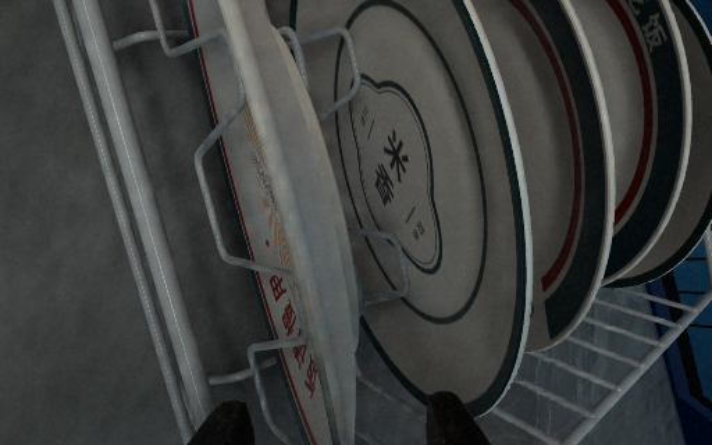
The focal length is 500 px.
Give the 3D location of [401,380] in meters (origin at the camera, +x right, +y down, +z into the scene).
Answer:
(0.019, 0.067, 0.211)

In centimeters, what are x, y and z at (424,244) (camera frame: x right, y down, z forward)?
(2.5, 0.8, 17.8)

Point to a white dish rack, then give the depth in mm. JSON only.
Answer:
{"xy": [202, 403], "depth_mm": 111}

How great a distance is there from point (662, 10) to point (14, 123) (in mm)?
234

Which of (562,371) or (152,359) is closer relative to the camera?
(152,359)

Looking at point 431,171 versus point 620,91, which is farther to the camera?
point 620,91

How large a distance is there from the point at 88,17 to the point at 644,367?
266 millimetres

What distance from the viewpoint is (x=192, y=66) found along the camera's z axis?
23.6 cm

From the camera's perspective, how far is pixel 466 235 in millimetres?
150

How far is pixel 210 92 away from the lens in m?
0.215

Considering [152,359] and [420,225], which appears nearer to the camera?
[420,225]

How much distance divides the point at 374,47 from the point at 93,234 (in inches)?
5.33

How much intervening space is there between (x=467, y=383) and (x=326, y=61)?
147 mm

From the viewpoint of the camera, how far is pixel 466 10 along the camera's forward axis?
0.340 feet

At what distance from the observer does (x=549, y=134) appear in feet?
0.560

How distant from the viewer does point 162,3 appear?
0.230m

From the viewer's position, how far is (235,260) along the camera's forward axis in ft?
0.653

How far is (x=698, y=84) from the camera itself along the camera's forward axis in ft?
0.681
